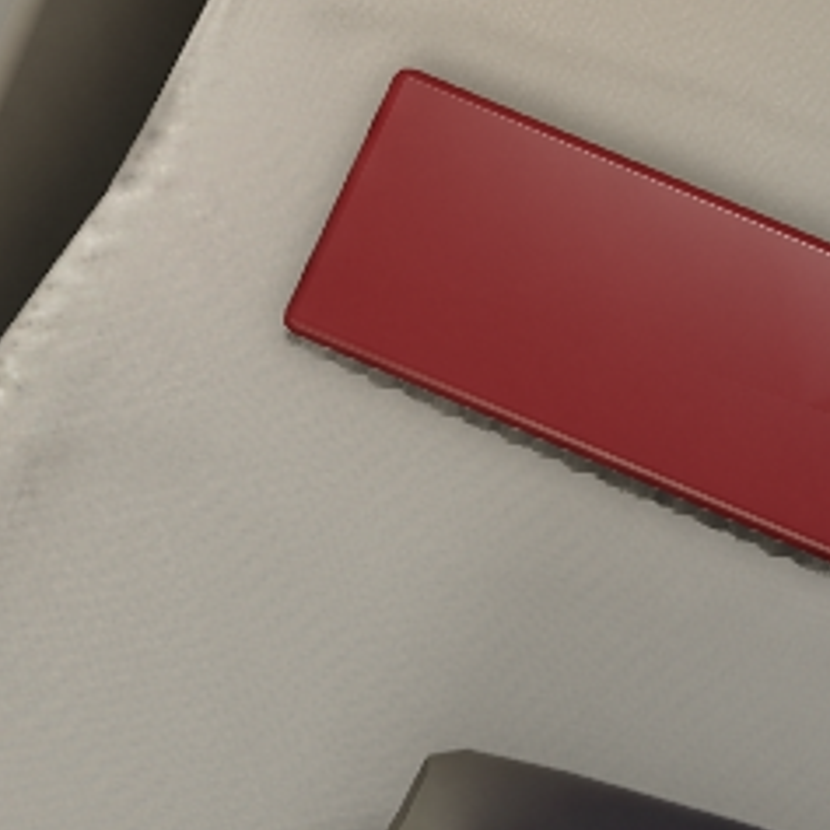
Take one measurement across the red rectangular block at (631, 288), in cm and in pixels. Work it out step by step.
Real size ≈ 7.2 cm
Edge pixels: (563, 450), (678, 179)
Size in the image = √((678 − 563)² + (450 − 179)²) = 294 px
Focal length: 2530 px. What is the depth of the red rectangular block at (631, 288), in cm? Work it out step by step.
Distance = focal length × real size ÷ size in the image = 2530 × 7.2 ÷ 294 = 62.0 cm
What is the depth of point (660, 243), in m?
0.61
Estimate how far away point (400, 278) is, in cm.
60.9
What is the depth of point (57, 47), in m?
0.79
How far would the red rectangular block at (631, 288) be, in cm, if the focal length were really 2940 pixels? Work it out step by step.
Distance = focal length × real size ÷ size in the image = 2940 × 7.2 ÷ 294 = 72.0 cm
